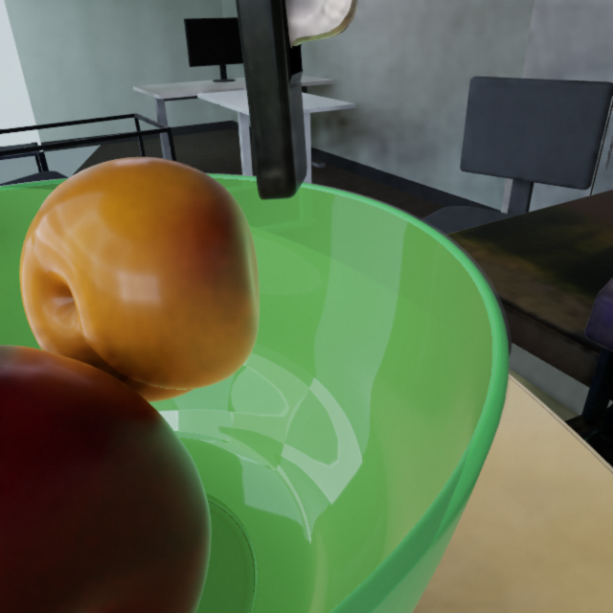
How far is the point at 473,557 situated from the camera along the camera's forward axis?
0.452 feet

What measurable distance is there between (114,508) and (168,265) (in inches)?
1.79

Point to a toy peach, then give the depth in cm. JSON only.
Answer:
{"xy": [169, 293], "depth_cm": 10.3}

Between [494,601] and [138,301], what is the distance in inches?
4.31

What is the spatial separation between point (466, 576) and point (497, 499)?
0.093 feet

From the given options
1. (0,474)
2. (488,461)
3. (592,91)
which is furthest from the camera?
(592,91)

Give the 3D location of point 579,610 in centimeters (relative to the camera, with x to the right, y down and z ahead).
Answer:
(6.5, 7.2, 12.5)

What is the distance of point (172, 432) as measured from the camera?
10.0 cm

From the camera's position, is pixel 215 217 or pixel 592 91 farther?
pixel 592 91

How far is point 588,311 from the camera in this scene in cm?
31.8

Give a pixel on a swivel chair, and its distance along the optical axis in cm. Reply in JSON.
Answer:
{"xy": [523, 123], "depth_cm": 155.6}

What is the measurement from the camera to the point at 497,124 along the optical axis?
1.605 m

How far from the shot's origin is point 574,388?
113.0 cm

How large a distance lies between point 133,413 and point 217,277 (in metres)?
0.032

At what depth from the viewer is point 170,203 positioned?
0.107 metres

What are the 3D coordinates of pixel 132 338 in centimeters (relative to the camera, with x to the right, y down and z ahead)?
(-3.4, 0.6, 10.4)

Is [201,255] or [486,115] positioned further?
[486,115]

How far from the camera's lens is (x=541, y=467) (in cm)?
16.4

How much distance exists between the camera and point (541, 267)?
0.373m
